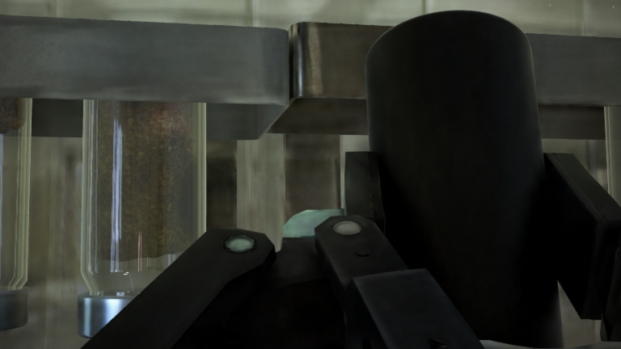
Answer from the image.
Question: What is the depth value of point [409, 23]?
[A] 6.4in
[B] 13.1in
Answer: A

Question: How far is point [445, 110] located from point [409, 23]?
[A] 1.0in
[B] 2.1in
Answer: A

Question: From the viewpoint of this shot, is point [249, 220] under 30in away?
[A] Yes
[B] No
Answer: A

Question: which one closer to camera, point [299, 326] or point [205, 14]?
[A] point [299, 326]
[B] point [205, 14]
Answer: A

